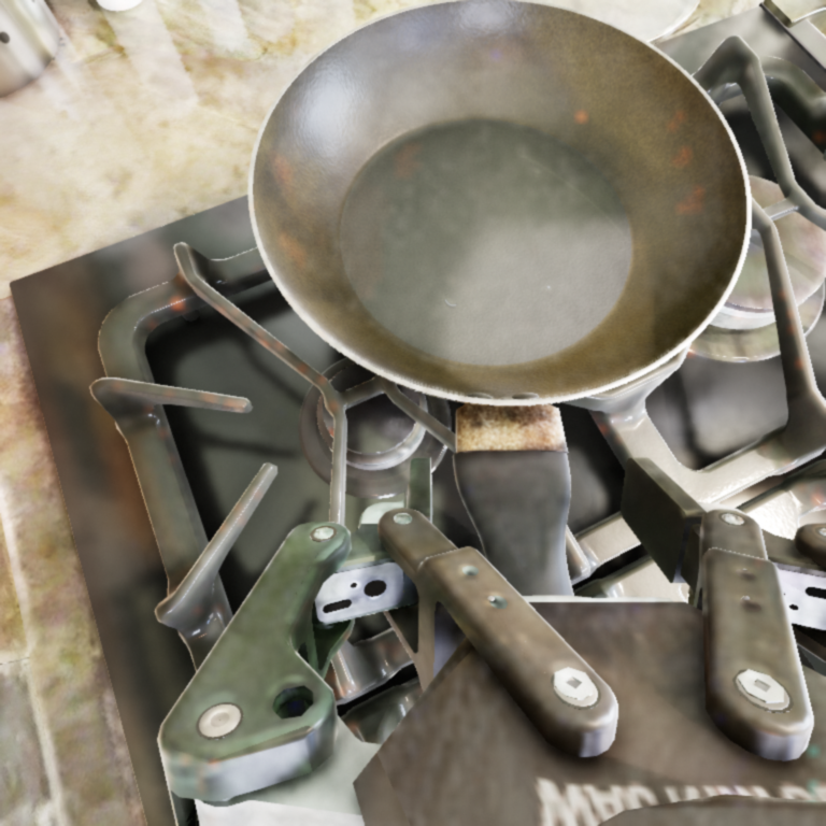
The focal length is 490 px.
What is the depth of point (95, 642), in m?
0.24
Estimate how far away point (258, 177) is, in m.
0.20
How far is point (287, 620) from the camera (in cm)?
8.7
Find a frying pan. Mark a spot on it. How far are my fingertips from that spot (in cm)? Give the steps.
Where the fingertips would meet: at (525, 476), depth ≈ 17.0 cm
Frying pan: at (523, 281), depth ≈ 22.9 cm
Forward = object depth - fingertip depth = 22.9 - 17.0 = 5.9 cm
Right of the fingertips ≈ 1.2 cm
Down from the fingertips ≈ -8.3 cm
Straight-line distance = √(forward² + right² + down²) = √(5.9² + 1.2² + (-8.3)²) = 10.3 cm
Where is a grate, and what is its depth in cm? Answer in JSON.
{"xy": [162, 467], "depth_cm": 23.6}
